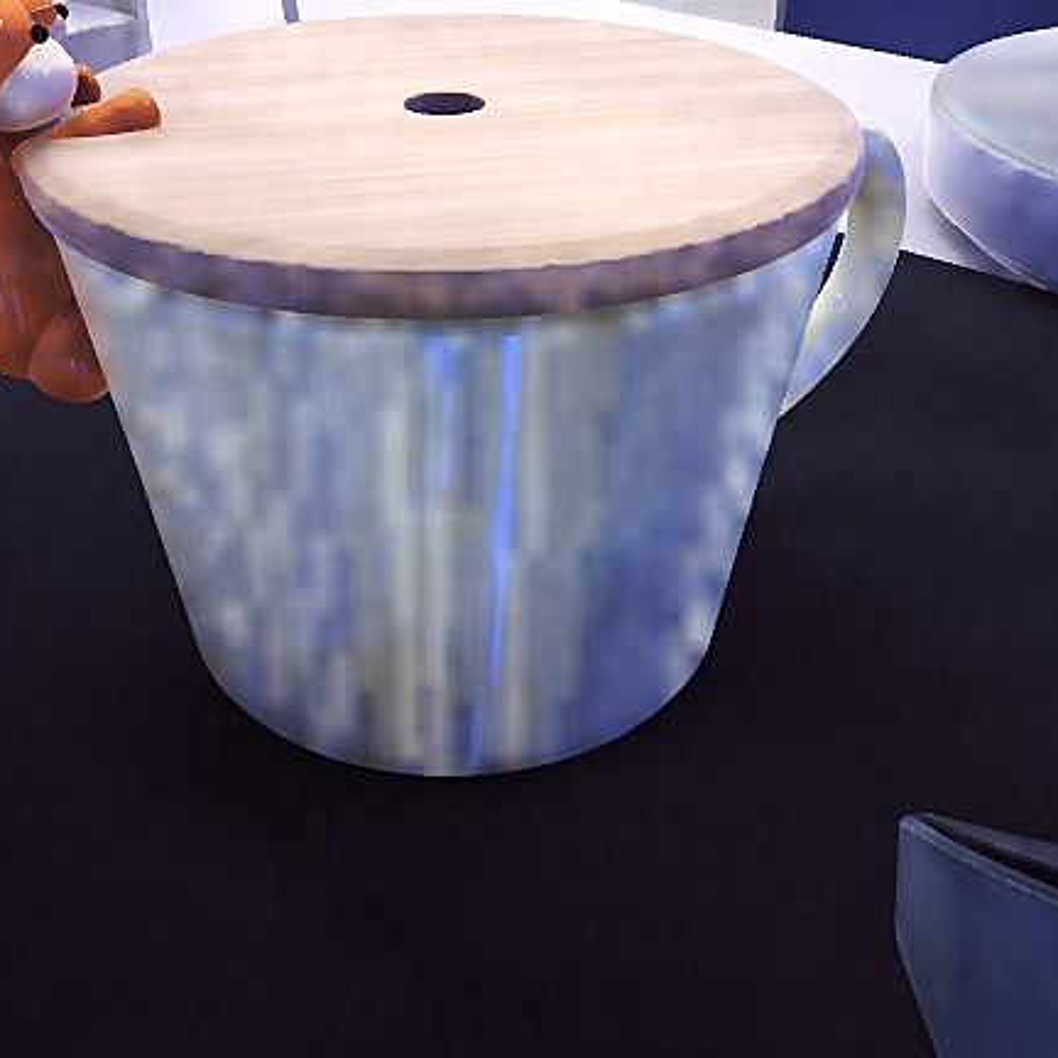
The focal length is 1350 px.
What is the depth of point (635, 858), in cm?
16.7
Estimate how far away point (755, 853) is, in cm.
16.8
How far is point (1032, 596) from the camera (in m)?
0.212
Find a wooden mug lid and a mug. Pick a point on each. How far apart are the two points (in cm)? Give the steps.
Wooden mug lid: pixel (348, 123), depth ≈ 16.1 cm
Mug: pixel (336, 522), depth ≈ 14.9 cm
Gap across the image ≈ 4.8 cm
Depth gap = 16.1 - 14.9 = 1.2 cm
Total distance = √(gap across the image² + depth gap²) = √(4.8² + 1.2²) = 4.9 cm
